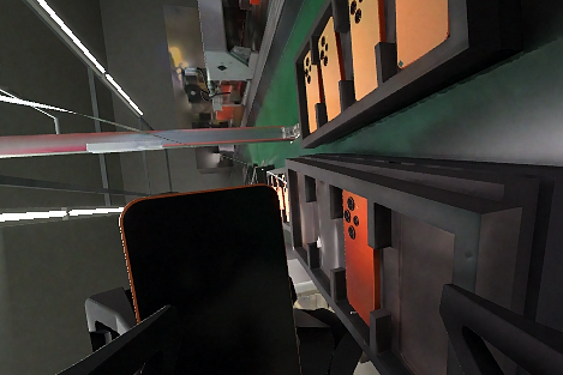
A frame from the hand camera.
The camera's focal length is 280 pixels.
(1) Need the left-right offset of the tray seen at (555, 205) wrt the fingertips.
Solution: right 16.9 centimeters
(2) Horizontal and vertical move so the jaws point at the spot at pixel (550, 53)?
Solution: right 21.0 centimeters, then up 9.8 centimeters
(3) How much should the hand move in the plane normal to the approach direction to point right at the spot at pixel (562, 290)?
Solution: right 19.4 centimeters, then down 6.7 centimeters
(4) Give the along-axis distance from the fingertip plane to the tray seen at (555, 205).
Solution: 8.5 centimeters
